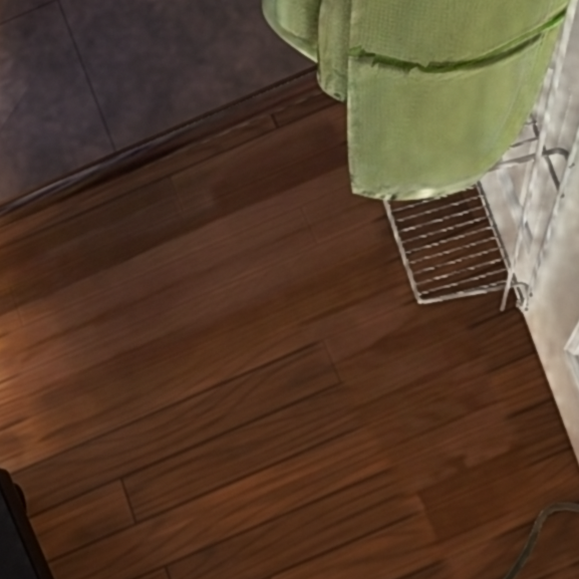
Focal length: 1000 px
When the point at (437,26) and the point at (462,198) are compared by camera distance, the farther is the point at (462,198).
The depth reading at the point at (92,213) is 4.3 feet.
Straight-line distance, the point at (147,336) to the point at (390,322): 1.0 feet.
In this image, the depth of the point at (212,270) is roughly 4.2 feet.
